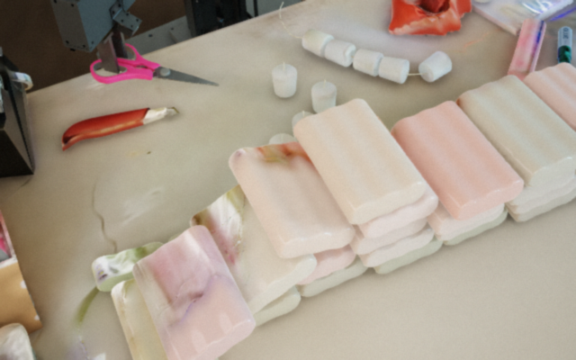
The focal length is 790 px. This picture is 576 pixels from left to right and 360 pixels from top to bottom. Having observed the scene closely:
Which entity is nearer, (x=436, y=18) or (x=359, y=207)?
(x=359, y=207)

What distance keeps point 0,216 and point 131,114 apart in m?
0.332

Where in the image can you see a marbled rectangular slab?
[208,303]

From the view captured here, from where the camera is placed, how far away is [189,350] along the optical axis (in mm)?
864

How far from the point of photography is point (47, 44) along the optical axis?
2553mm

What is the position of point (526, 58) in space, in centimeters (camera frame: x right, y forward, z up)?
(37.2, 123.3, 19.0)

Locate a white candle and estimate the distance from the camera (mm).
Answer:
[319, 44], 1271 mm

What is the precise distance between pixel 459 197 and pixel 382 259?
124 mm

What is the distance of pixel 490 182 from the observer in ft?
3.055

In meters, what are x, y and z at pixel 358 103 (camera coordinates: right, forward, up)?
(0.088, 0.983, 0.096)

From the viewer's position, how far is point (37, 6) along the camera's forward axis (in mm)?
2696

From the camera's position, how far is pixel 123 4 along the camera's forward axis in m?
1.154

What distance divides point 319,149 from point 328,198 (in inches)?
2.33

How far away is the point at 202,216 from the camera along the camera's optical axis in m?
0.993

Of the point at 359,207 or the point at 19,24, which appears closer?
the point at 359,207

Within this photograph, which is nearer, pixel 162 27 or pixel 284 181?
pixel 284 181

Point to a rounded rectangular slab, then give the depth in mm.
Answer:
(415,238), 968 mm

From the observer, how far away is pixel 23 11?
8.796 ft

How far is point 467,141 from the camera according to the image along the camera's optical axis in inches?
38.54

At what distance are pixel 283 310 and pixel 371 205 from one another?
181mm
